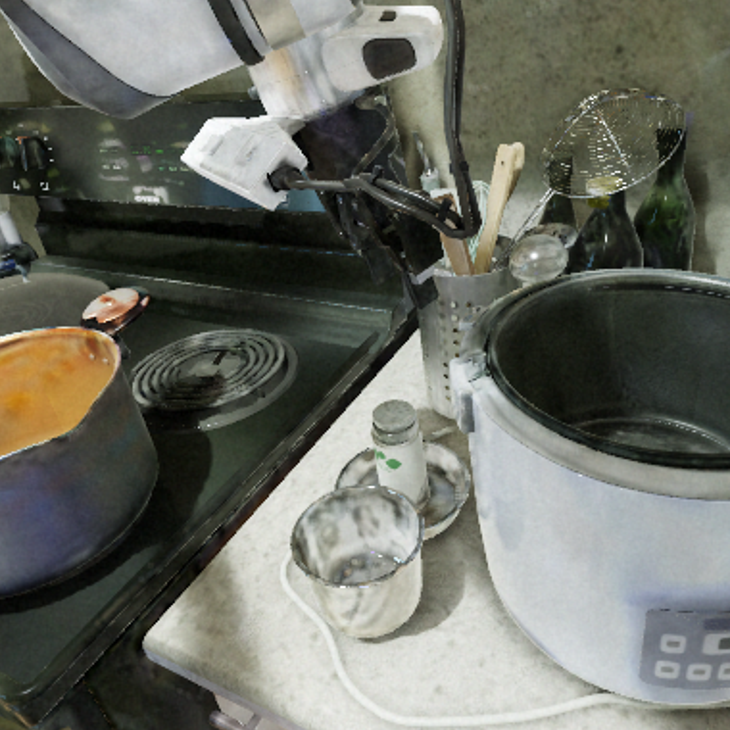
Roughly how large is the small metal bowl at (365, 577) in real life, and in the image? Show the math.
Physical span: about 11.8 cm
Opposite edges: (357, 484), (357, 637)
Span in pixels = 637 - 484 = 153 px
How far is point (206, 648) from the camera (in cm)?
52.1
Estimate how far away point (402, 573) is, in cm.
47.4
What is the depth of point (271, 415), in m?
0.734
